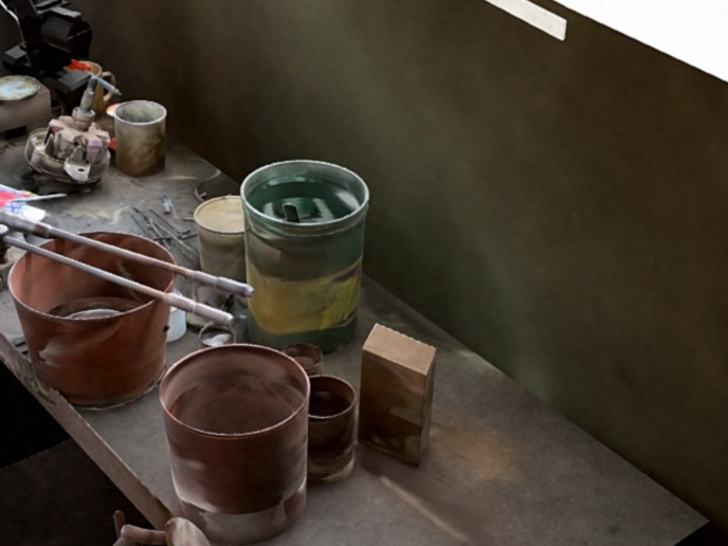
[request] What's the difference between how far the alternator rotor at (69,143) is and how far the brown box at (405,366) is from the camera? [feet]
[reply] 1.7 ft
[request] Along the viewing direction, how far away is the spot at pixel (44,173)? [feet]
[reply] 7.4 ft
[request] The open metal can at (144,138) is further than the spot at pixel (139,379) by how much? [feet]
[reply] 1.5 ft
[request] Quick one: the reddish-brown cylindrical container at (240,441) nearer the lens than the spot at pixel (15,83)?
[reply] Yes
[request] How far into the scene is the spot at pixel (20,189), counting from the camera? [feet]
[reply] 7.5 ft
[request] How far is the spot at pixel (139,379) located from the reddish-brown cylindrical container at (240,441)? [feet]
[reply] 1.1 ft
